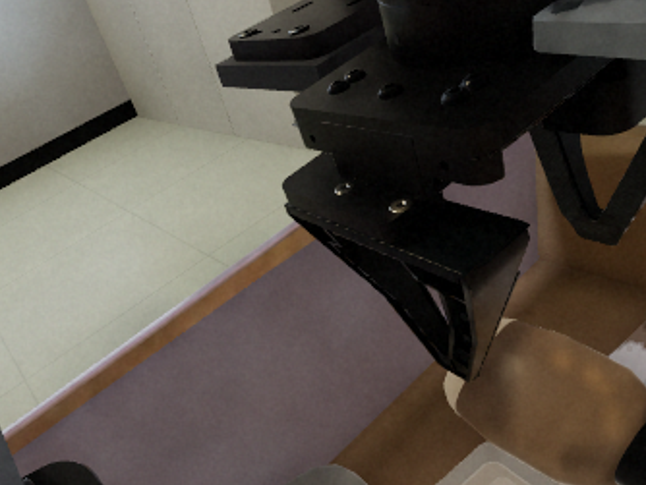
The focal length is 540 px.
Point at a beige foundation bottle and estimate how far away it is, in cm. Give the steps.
Pixel: (527, 414)
Endpoints: (515, 457), (582, 343)
Apparent span = √((582 − 515)² + (457 − 343)²) = 132 px
Actual span ≈ 5.0 cm
Distance from the camera = focal length × actual span / apparent span = 540 × 5.0 / 132 = 20.5 cm
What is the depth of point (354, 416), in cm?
25.4
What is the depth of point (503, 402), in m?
0.208
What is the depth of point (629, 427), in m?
0.179
